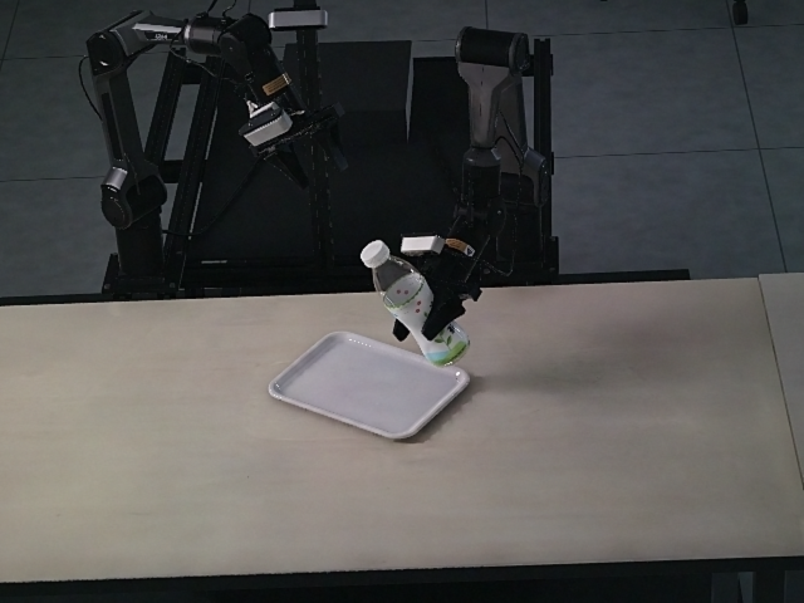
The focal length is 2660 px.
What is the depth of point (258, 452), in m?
3.87
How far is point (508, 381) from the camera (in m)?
3.99
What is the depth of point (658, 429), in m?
3.87
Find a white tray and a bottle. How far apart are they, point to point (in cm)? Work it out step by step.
White tray: at (402, 398), depth ≈ 396.0 cm
Bottle: at (387, 275), depth ≈ 385.3 cm
Offset in the image plane ≈ 18.3 cm
Depth offset = 396.0 − 385.3 = 10.7 cm
Total distance = √(offset in the image plane² + depth offset²) = √(18.3² + 10.7²) = 21.2 cm
